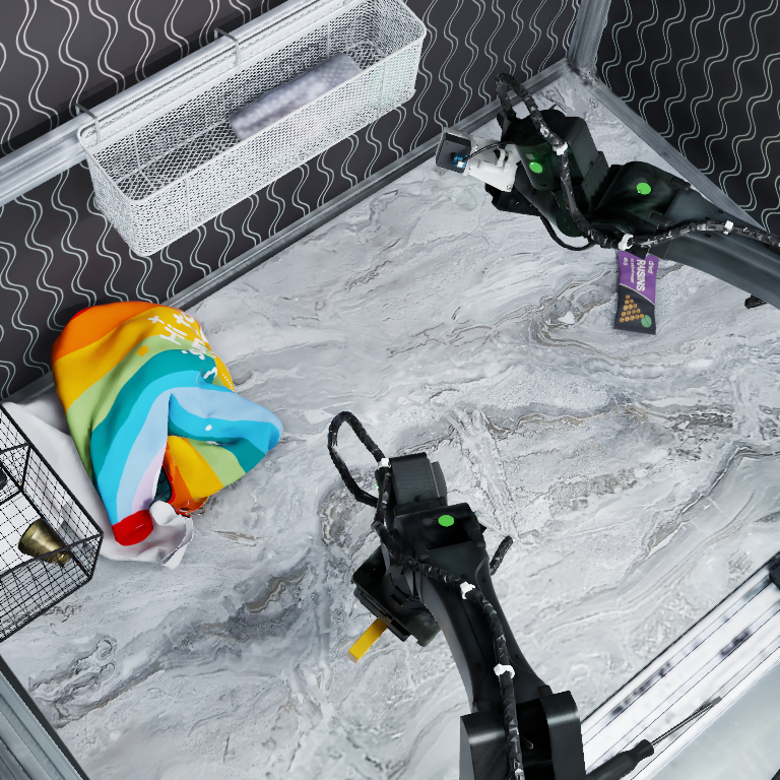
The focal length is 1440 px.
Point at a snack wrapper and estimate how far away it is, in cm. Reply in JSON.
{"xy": [641, 319], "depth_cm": 184.4}
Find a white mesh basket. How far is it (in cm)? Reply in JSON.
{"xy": [111, 201], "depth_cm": 145.8}
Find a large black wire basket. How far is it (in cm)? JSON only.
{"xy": [75, 501], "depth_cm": 129.7}
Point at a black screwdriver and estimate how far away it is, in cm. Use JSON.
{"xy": [615, 764], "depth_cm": 154.1}
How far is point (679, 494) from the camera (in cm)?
173.6
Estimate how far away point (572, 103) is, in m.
2.030
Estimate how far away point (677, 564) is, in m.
1.690
